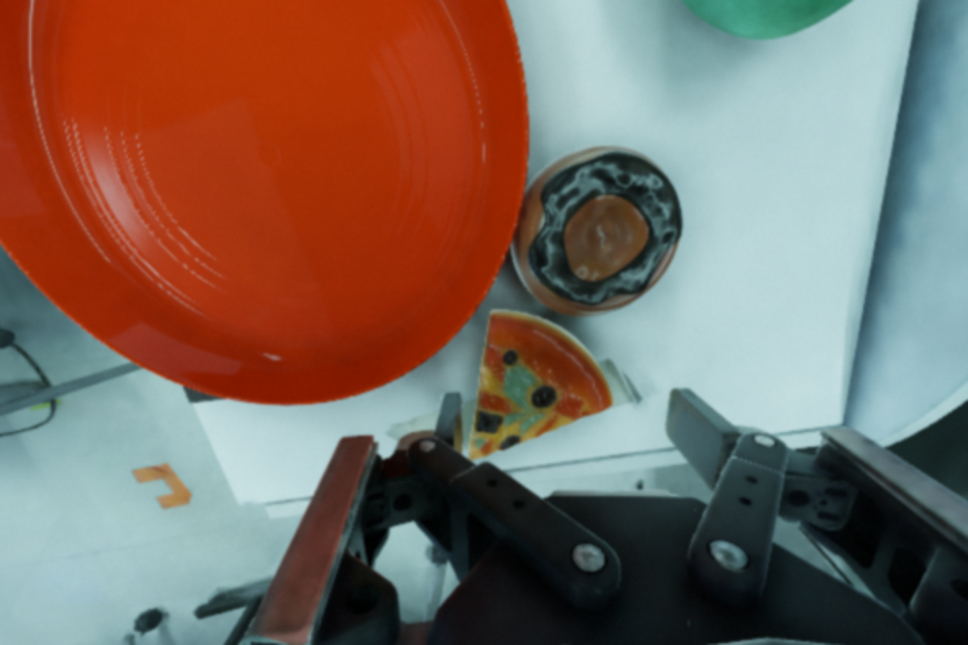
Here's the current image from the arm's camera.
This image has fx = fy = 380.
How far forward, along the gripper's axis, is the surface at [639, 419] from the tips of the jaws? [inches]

0.2 inches

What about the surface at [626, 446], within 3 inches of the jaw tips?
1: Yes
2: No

1

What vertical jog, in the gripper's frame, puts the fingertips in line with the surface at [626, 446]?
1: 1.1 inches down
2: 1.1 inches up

1

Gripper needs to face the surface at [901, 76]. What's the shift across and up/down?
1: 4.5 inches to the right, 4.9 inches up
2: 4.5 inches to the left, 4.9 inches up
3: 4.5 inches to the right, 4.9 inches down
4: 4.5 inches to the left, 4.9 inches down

1

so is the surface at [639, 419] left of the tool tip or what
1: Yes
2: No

2

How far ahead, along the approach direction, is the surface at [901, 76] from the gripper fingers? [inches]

0.2 inches

